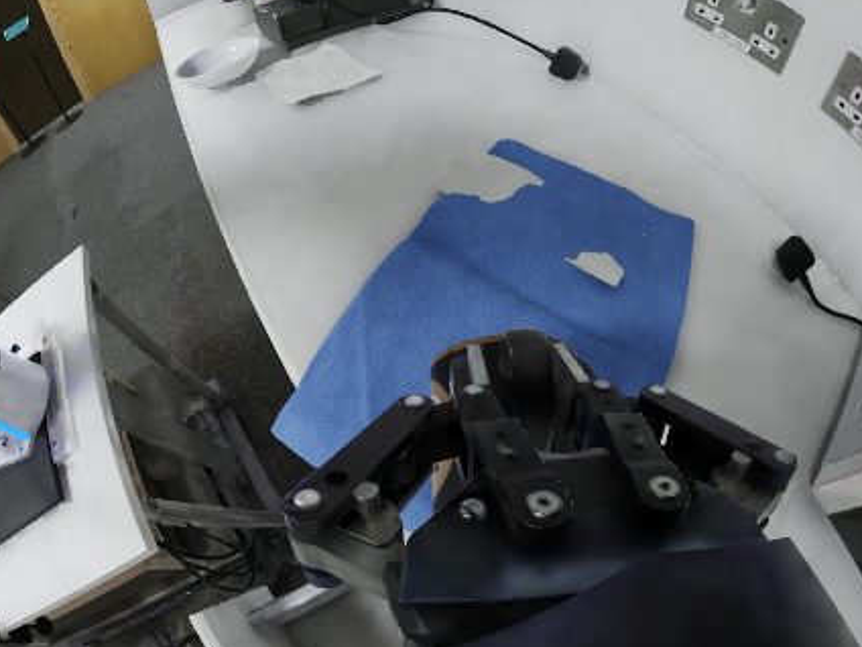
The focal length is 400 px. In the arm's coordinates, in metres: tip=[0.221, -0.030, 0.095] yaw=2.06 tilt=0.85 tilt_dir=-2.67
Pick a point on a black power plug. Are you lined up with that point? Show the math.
Black power plug: at (785, 261)
Spot straight below the gripper: (504, 388)
Error right in the picture ~ 0.347 m
Error up in the picture ~ 0.143 m
Picture right, in the arm's axes = (cos(yaw), sin(yaw)) = (cos(2.06), sin(2.06)) = (-0.470, 0.883)
Picture up, in the arm's axes = (-sin(yaw), cos(yaw)) = (-0.883, -0.470)
Move = error right * picture right + error up * picture up = 0.347 * (-0.470, 0.883) + 0.143 * (-0.883, -0.470) = (-0.289, 0.239) m
Goal = tip + move = (0.221, -0.030) + (-0.289, 0.239) = (-0.068, 0.209) m
Length of the move = sqrt((-0.289)**2 + 0.239**2) = 0.375 m
Lined up (within 0.02 m)? 0.375 >= 0.02, so no
